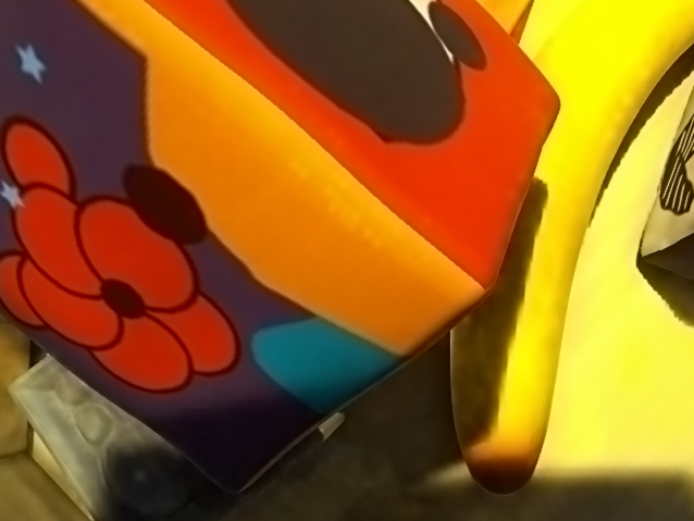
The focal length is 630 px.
Can you measure the spot at (90, 147) to the spot at (230, 205) (meters)? Round it.
Answer: 0.02 m
need distance the spot at (48, 210) to the spot at (380, 9)
Answer in meters. Round it.
Answer: 0.06 m
Order the spot at (48, 210) and the spot at (678, 339) by distance to the camera: which is closest?
Answer: the spot at (48, 210)
Tell me if the spot at (616, 370) is farther away than the spot at (380, 9).
Answer: yep
The spot at (616, 370) and the spot at (678, 339): distance (meters)? Round it.
Answer: 0.02 m
How far is the spot at (412, 216) from me, looking through this camera (meters)? Round it.
Answer: 0.07 m
How far from the camera would you say the spot at (230, 205) is (meters)? Round it.
Answer: 0.08 m
Depth to the spot at (90, 147), please. Answer in meters. Round it.
Answer: 0.08 m
